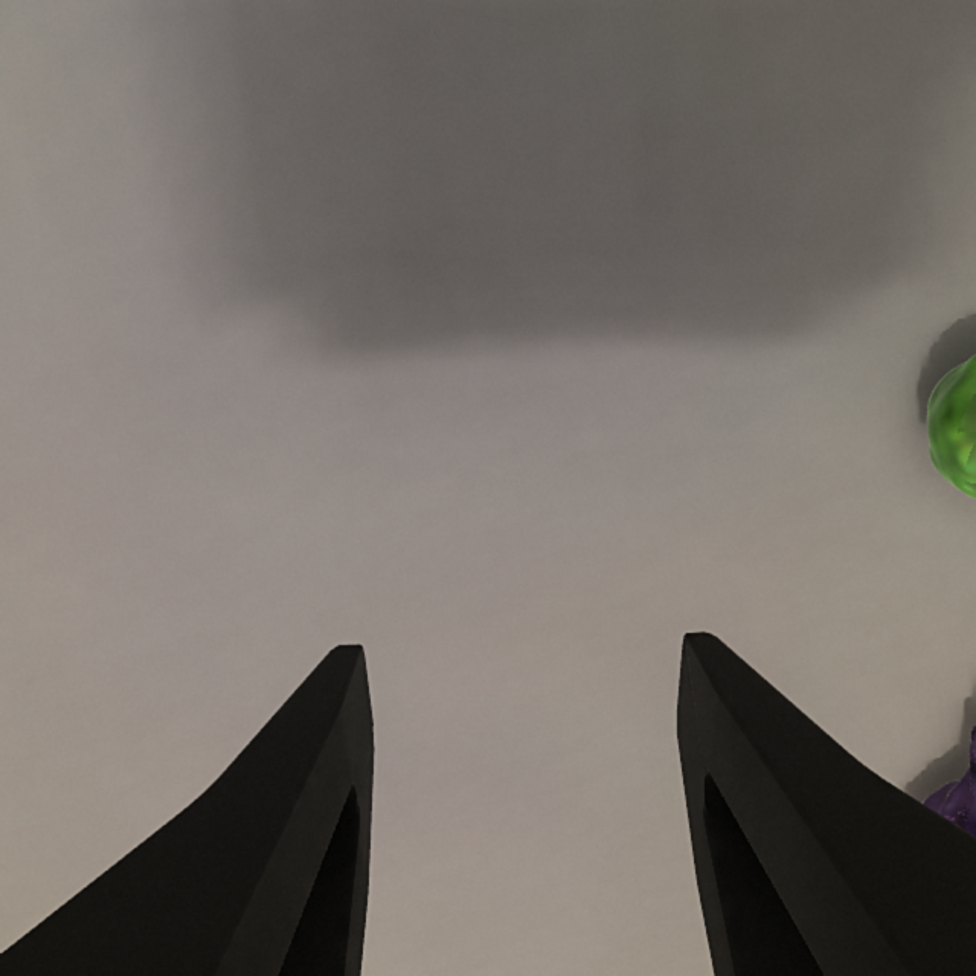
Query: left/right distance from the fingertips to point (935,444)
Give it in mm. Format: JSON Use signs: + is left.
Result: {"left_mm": -69}
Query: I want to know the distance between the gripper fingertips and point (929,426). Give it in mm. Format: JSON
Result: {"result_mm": 95}
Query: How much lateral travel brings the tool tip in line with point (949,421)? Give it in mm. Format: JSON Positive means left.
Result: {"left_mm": -70}
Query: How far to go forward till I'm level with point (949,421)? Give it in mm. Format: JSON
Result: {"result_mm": 61}
